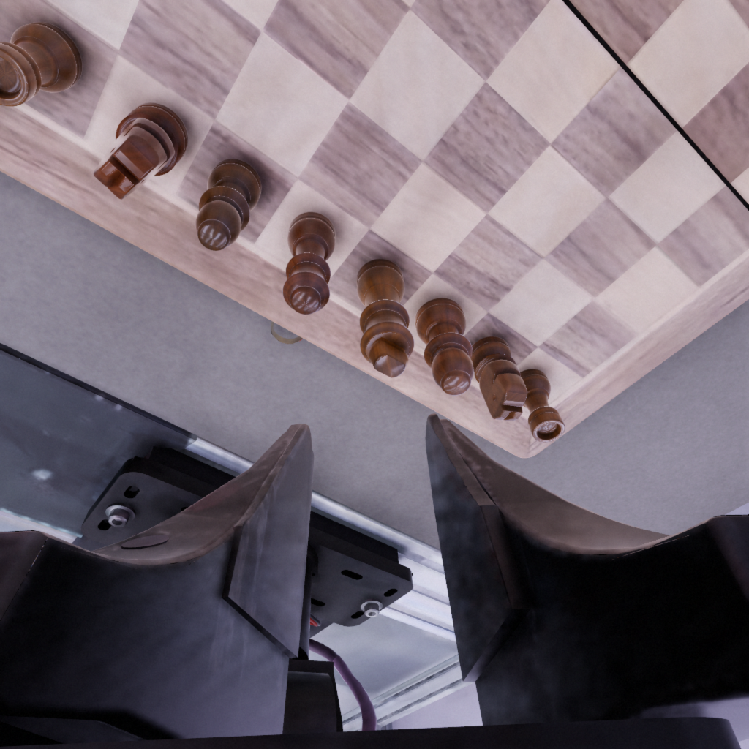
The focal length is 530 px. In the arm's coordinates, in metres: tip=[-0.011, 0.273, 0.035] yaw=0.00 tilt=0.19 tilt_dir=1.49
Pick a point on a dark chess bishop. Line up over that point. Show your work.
Dark chess bishop: pixel (224, 184)
Spot straight below the gripper: (363, 338)
Gap right in the image ≈ -0.042 m
Gap up in the image ≈ 0.039 m
Image right, in the arm's axes = (cos(yaw), sin(yaw)) = (cos(0.00), sin(0.00)) = (1.000, 0.000)
Image up, in the arm's axes = (-sin(yaw), cos(yaw)) = (0.000, 1.000)
Move = gap right × image right + gap up × image up = -0.042 × (1.000, 0.000) + 0.039 × (0.000, 1.000) = (-0.042, 0.039) m
Goal = tip + move = (-0.011, 0.273) + (-0.042, 0.039) = (-0.053, 0.312) m
Length of the move = √((-0.042)² + 0.039²) = 0.057 m
Lined up to begin with (within 0.02 m)? 0.057 ≥ 0.02, so no
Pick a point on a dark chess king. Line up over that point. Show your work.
Dark chess king: pixel (381, 277)
Spot straight below the gripper: (363, 338)
Gap right in the image ≈ 0.007 m
Gap up in the image ≈ 0.004 m
Image right, in the arm's axes = (cos(yaw), sin(yaw)) = (cos(0.00), sin(0.00)) = (1.000, 0.000)
Image up, in the arm's axes = (-sin(yaw), cos(yaw)) = (0.000, 1.000)
Move = gap right × image right + gap up × image up = 0.007 × (1.000, 0.000) + 0.004 × (0.000, 1.000) = (0.007, 0.004) m
Goal = tip + move = (-0.011, 0.273) + (0.007, 0.004) = (-0.004, 0.277) m
Length of the move = √(0.007² + 0.004²) = 0.008 m
Lined up to begin with (within 0.02 m)? 0.008 < 0.02, so yes
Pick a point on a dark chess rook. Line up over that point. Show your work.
Dark chess rook: pixel (26, 53)
Spot straight below the gripper: (363, 338)
Gap right in the image ≈ -0.083 m
Gap up in the image ≈ 0.077 m
Image right, in the arm's axes = (cos(yaw), sin(yaw)) = (cos(0.00), sin(0.00)) = (1.000, 0.000)
Image up, in the arm's axes = (-sin(yaw), cos(yaw)) = (0.000, 1.000)
Move = gap right × image right + gap up × image up = -0.083 × (1.000, 0.000) + 0.077 × (0.000, 1.000) = (-0.083, 0.077) m
Goal = tip + move = (-0.011, 0.273) + (-0.083, 0.077) = (-0.094, 0.350) m
Length of the move = √((-0.083)² + 0.077²) = 0.113 m
Lined up to begin with (within 0.02 m)? 0.113 ≥ 0.02, so no
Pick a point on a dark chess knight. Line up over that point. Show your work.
Dark chess knight: pixel (507, 399)
Spot straight below the gripper: (363, 338)
Gap right in the image ≈ 0.053 m
Gap up in the image ≈ -0.037 m
Image right, in the arm's axes = (cos(yaw), sin(yaw)) = (cos(0.00), sin(0.00)) = (1.000, 0.000)
Image up, in the arm's axes = (-sin(yaw), cos(yaw)) = (0.000, 1.000)
Move = gap right × image right + gap up × image up = 0.053 × (1.000, 0.000) + (-0.037) × (0.000, 1.000) = (0.053, -0.037) m
Goal = tip + move = (-0.011, 0.273) + (0.053, -0.037) = (0.042, 0.236) m
Length of the move = √(0.053² + (-0.037)²) = 0.065 m
Lined up to begin with (within 0.02 m)? 0.065 ≥ 0.02, so no
